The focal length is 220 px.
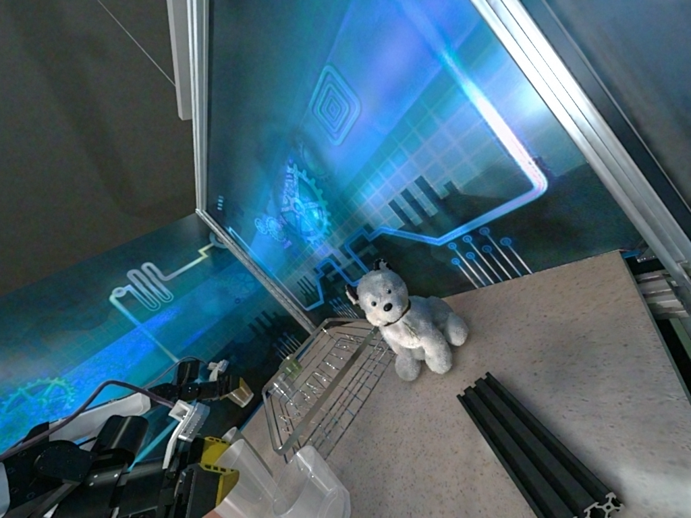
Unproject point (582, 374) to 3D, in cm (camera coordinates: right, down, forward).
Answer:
(27.7, 13.5, 25.2)

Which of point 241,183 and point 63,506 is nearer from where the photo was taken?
point 63,506

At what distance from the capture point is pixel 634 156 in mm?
284

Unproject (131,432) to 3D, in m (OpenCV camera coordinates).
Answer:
(-0.354, 0.288, 0.358)

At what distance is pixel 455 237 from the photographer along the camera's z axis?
483 mm

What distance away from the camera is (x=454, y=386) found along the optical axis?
1.171 feet

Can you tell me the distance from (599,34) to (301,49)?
0.485 meters

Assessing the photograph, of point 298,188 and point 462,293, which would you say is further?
point 298,188

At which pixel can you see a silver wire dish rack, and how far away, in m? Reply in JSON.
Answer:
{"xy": [360, 349], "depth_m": 0.451}

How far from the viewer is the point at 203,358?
946 mm

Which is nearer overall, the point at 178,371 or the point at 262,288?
the point at 178,371

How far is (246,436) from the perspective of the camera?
0.784 metres

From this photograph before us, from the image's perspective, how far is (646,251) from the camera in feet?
1.003

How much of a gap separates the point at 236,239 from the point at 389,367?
40.13 inches

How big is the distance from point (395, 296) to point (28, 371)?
121.4 centimetres

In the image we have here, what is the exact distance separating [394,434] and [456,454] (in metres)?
0.115

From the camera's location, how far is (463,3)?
11.52 inches

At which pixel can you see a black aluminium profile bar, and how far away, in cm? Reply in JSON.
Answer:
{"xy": [507, 432], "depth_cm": 24.3}

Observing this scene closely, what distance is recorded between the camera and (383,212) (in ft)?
1.819
